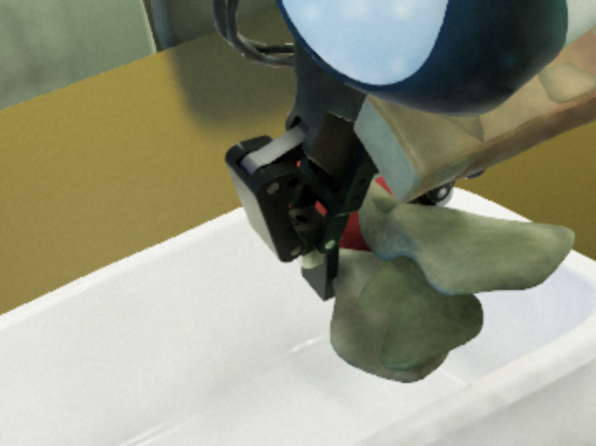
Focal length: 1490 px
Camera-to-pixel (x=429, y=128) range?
52.3 cm
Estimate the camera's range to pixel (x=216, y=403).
92.1 cm
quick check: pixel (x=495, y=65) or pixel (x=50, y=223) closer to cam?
pixel (x=495, y=65)
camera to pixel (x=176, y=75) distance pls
144.0 cm
